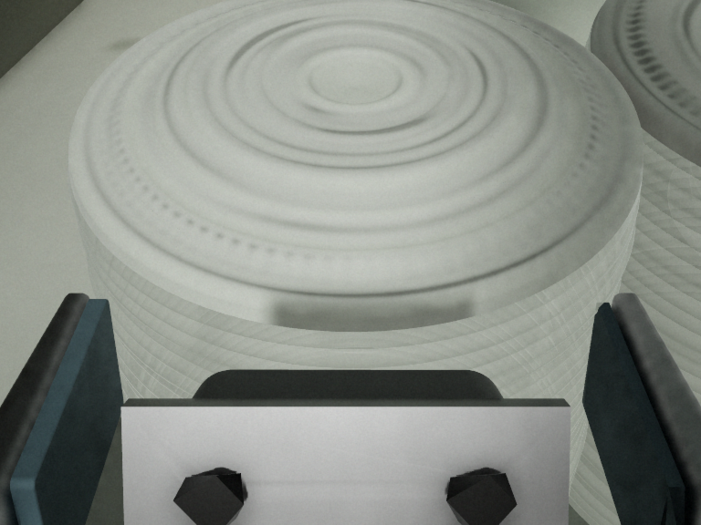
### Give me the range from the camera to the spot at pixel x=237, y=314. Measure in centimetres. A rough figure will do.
I'd estimate 14 centimetres.

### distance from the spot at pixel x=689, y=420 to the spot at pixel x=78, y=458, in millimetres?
~84 millimetres

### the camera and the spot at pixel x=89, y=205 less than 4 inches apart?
Nope

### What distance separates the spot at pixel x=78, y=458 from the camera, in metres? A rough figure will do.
Approximately 0.14 metres.

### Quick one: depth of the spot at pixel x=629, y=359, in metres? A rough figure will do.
Roughly 0.14 metres.

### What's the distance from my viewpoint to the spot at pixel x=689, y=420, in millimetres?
About 130 millimetres.

